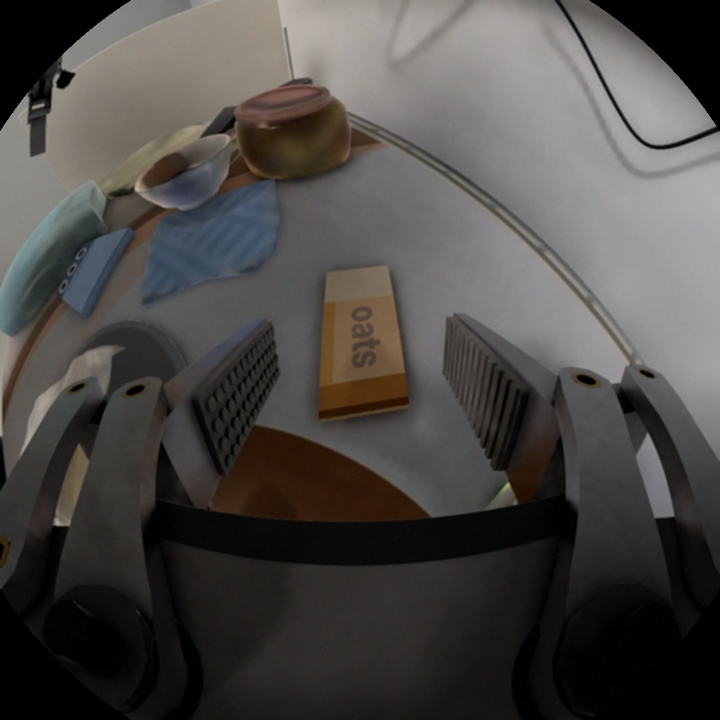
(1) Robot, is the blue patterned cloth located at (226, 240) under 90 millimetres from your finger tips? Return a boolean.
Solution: false
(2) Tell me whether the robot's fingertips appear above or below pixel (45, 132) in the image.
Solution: The robot's fingertips appear below pixel (45, 132) in the image.
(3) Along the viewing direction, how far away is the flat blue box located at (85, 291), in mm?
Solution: Seen from the camera, the flat blue box located at (85, 291) lies at a depth of 195 millimetres.
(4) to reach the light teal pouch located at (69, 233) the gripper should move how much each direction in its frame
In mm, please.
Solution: Expressed in the hand's own frame, the displacement to the light teal pouch located at (69, 233) is 355 millimetres left, 97 millimetres up and 151 millimetres forward.
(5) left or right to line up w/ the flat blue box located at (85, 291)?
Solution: The lateral correction needed for the flat blue box located at (85, 291) is to the left.
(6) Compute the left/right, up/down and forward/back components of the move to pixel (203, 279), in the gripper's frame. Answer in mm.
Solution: The TCP reaches pixel (203, 279) after a tool-frame translation of 121 millimetres left, 15 millimetres up and 106 millimetres forward.
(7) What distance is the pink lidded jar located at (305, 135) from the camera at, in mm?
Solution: From the lens, the pink lidded jar located at (305, 135) is about 202 millimetres away.
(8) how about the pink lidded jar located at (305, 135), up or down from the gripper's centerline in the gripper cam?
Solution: Pointing the TCP at the pink lidded jar located at (305, 135) means moving it in the image up.
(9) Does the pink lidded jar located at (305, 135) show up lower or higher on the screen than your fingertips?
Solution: The pink lidded jar located at (305, 135) is higher in the 2D image.
